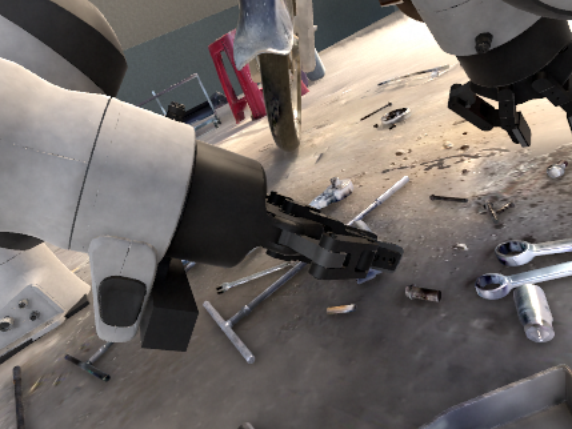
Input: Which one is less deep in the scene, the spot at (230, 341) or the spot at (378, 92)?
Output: The spot at (230, 341)
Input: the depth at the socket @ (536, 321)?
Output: About 262 mm
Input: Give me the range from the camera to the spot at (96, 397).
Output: About 426 mm
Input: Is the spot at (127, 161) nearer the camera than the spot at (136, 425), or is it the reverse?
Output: The spot at (127, 161)
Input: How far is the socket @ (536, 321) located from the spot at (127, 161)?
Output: About 287 mm
